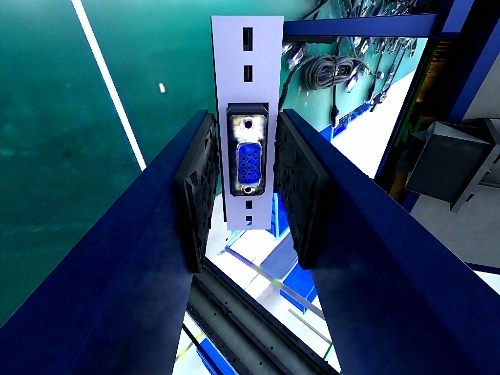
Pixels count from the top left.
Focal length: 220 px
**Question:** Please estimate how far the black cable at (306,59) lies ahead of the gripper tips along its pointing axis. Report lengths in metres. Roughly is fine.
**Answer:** Approximately 0.16 m

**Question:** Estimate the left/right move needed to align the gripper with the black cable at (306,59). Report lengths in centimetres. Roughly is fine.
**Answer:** Right 6 cm

